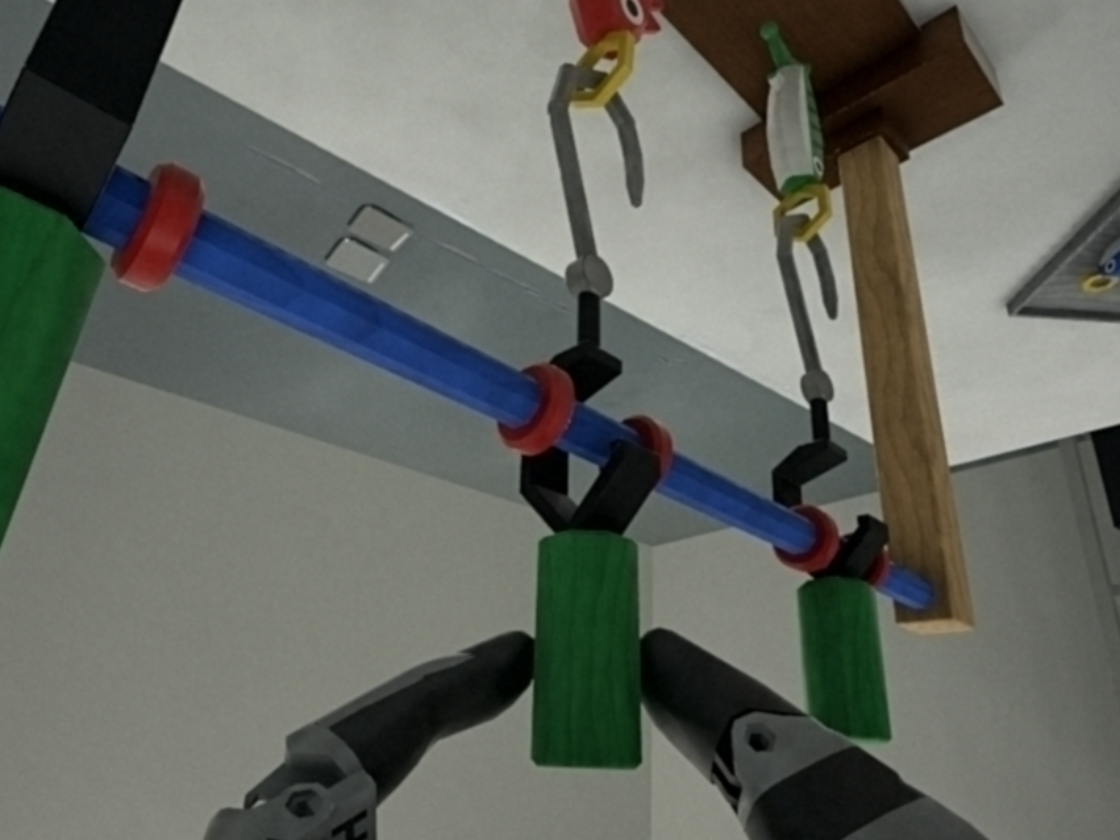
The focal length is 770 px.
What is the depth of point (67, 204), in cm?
7.8
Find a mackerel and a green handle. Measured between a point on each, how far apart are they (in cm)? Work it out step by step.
Mackerel: pixel (794, 131), depth ≈ 22.9 cm
Green handle: pixel (599, 598), depth ≈ 11.6 cm
Offset across the image ≈ 13.2 cm
Depth offset = 22.9 - 11.6 = 11.3 cm
Distance = √(offset across the image² + depth offset²) = √(13.2² + 11.3²) = 17.4 cm
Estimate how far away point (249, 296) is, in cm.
9.4
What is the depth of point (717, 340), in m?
0.462
